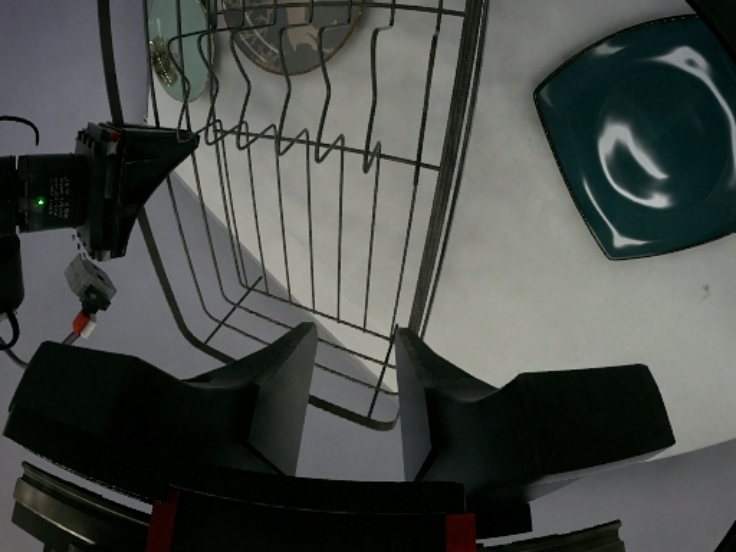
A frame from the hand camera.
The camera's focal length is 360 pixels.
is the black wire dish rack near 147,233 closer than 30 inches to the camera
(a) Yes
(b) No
(a) Yes
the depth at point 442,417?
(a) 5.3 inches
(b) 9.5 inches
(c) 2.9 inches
(c) 2.9 inches
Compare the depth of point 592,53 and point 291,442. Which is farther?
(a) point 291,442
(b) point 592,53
(b) point 592,53
